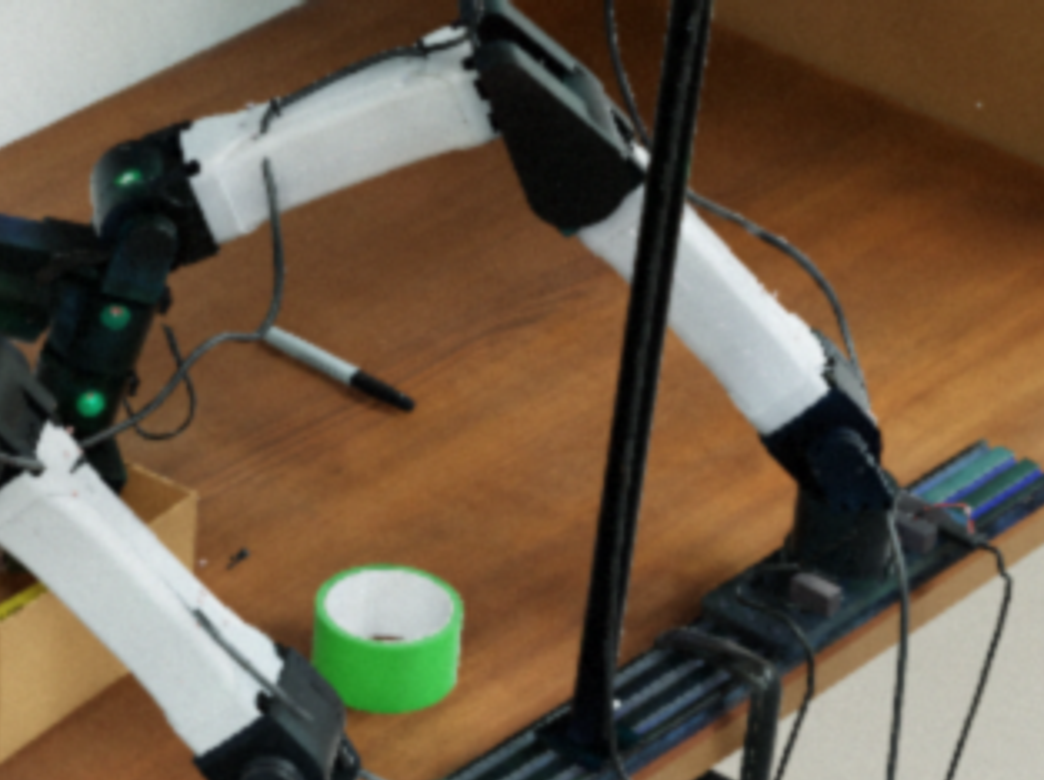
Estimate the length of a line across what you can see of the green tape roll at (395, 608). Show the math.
Physical size: about 8.9 cm
Opposite edges: (313, 632), (460, 645)
Size in the image = sqrt((460 - 313)^2 + (645 - 632)^2) = 148 px
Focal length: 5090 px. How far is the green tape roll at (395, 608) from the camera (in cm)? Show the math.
Depth = focal length * physical size / size in the image = 5090 * 8.9 / 148 = 306.1 cm
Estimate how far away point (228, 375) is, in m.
3.415
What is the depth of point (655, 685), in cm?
310.2
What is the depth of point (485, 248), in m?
3.559
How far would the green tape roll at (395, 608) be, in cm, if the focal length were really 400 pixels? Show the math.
Depth = focal length * physical size / size in the image = 400 * 8.9 / 148 = 24.1 cm
